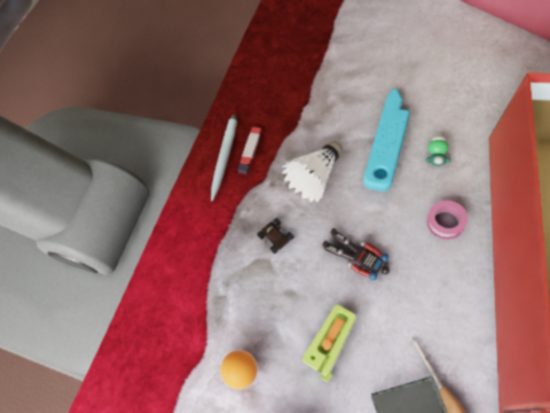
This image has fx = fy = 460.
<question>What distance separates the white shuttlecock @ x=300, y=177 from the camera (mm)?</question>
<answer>594 mm.</answer>
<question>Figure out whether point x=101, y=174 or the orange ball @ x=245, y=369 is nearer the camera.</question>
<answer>The orange ball @ x=245, y=369.</answer>
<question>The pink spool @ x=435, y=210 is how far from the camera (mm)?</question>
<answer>534 mm.</answer>
